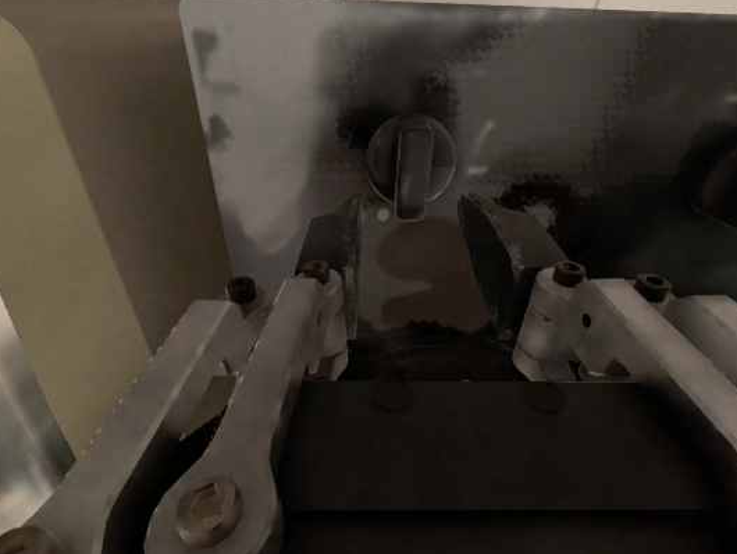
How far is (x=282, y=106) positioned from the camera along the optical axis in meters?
0.156

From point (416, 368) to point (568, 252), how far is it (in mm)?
105

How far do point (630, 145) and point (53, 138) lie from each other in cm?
24.8

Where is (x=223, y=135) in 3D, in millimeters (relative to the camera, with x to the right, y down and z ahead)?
(-63, -60, 163)

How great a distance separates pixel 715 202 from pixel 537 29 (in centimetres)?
10.9

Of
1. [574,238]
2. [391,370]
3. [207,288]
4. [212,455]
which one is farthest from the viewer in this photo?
[207,288]

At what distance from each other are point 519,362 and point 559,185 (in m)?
0.121

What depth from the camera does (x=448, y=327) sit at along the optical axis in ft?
0.719

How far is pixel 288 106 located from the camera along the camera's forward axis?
156mm

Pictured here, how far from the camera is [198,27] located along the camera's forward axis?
142mm

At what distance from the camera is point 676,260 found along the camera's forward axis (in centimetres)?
19.1

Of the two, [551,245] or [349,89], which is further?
[349,89]

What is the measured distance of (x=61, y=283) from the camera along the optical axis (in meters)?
0.170

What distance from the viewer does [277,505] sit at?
32mm

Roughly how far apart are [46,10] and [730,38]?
312mm

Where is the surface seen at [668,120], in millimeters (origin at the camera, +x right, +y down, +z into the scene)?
(123, -64, 155)

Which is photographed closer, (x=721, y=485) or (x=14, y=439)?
(x=721, y=485)

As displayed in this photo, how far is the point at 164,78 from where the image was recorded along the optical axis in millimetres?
264

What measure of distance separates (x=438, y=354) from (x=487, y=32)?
0.159m

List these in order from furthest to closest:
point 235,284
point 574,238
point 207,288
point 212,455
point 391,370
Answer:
point 207,288 → point 391,370 → point 574,238 → point 235,284 → point 212,455

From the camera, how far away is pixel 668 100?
15.1 cm

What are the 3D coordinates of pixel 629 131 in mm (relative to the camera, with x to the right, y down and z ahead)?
(109, -60, 158)

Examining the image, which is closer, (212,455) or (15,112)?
(212,455)
